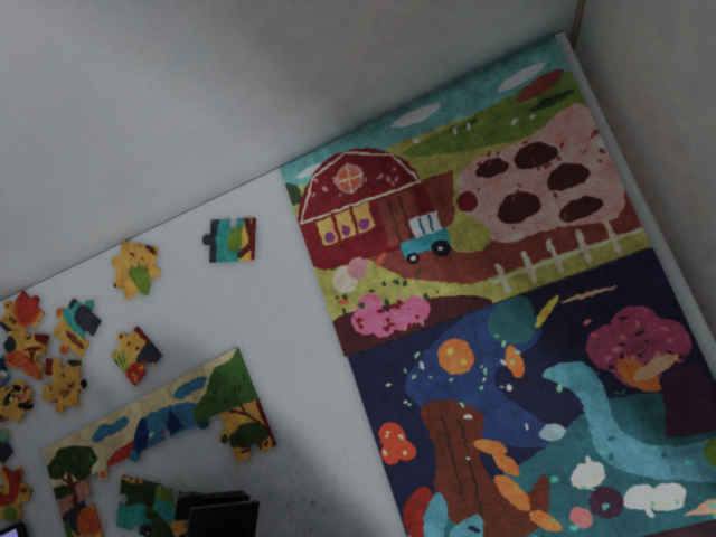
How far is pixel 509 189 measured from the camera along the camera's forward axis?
492mm

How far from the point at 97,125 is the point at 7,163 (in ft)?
0.28

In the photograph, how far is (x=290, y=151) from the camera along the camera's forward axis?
1.808ft

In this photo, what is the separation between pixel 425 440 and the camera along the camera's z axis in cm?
49.2

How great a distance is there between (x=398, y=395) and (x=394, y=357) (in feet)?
0.12

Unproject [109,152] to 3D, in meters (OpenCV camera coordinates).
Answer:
(-0.220, -0.102, 0.441)

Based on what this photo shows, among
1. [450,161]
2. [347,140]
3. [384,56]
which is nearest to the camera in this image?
[384,56]

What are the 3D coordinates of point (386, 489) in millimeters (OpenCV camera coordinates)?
(29, 222, 501)

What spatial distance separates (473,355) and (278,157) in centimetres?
29.7

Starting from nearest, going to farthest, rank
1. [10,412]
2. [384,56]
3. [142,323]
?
[384,56] < [142,323] < [10,412]

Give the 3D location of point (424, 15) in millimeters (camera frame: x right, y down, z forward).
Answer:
(54, -205, 405)

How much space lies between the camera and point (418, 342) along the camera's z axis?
19.83 inches

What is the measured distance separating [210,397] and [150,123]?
30.6cm

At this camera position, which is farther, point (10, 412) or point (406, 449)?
point (10, 412)

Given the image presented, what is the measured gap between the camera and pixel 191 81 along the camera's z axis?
388mm

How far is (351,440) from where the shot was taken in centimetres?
51.7

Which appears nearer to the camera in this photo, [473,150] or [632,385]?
[632,385]

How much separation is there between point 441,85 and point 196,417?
0.46 meters

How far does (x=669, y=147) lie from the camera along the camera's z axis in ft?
1.33

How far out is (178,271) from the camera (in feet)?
1.97

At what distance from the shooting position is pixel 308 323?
0.54 m

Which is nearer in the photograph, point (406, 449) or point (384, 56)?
point (384, 56)

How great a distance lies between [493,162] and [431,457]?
0.30 metres
